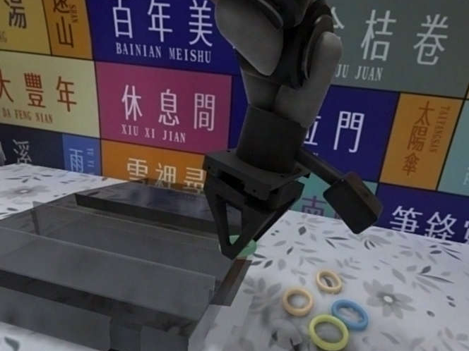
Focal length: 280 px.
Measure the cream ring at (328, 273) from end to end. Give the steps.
Real size ≈ 3.5 cm
Endpoints: (316, 275), (341, 288)
Size in pixels = √((341 - 316)² + (288 - 275)²) = 28 px
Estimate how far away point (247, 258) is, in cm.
41.1
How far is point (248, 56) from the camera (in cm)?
16.9
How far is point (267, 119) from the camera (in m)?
0.22
